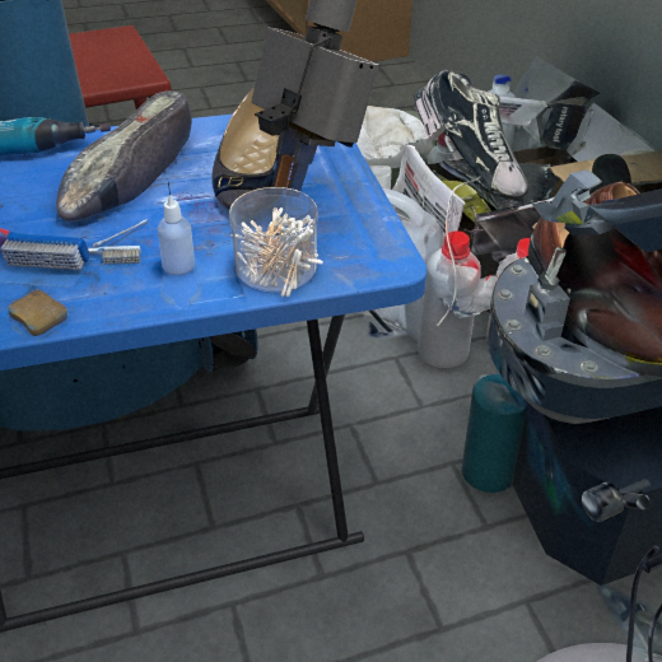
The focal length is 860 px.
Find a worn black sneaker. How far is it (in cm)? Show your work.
Location: (475, 124)
Edge pixels: (461, 156), (498, 107)
Apparent span = sqrt((498 - 461)^2 + (156 - 107)^2) = 61 px
Actual span: about 10.8 cm
Depth = focal length * actual span / apparent span = 860 * 10.8 / 61 = 152.3 cm
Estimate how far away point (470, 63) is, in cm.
225.5
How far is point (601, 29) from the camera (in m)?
1.763
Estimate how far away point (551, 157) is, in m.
1.795
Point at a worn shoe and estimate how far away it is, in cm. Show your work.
Location: (150, 150)
Edge pixels: (105, 135), (146, 188)
Apparent span = sqrt((146 - 105)^2 + (188 - 135)^2) = 67 px
Actual span: about 8.2 cm
Depth = focal length * actual span / apparent span = 860 * 8.2 / 67 = 105.3 cm
